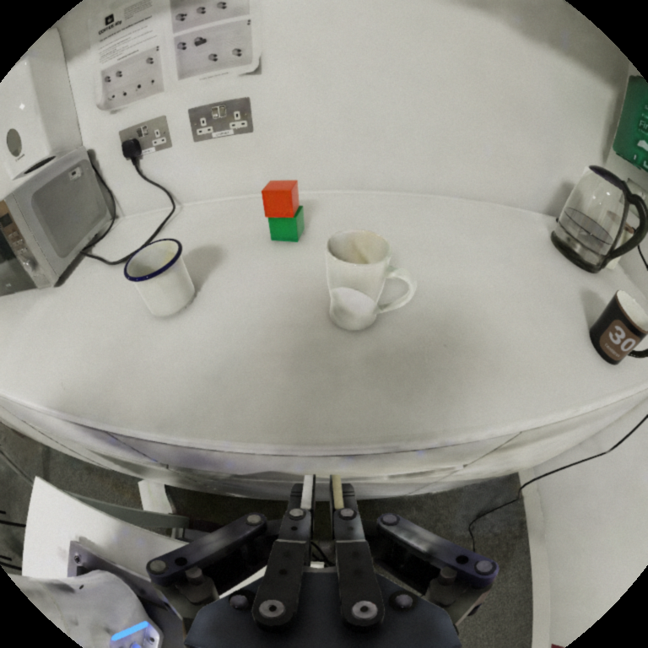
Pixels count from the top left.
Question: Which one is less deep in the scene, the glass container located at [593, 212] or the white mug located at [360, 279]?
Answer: The white mug

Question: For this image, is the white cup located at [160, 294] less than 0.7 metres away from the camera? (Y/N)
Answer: Y

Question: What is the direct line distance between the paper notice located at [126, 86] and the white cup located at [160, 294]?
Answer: 0.558 metres

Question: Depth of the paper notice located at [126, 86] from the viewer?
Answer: 0.353 metres

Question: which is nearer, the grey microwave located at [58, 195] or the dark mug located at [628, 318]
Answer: The dark mug

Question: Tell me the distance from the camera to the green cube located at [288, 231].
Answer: 0.457 metres

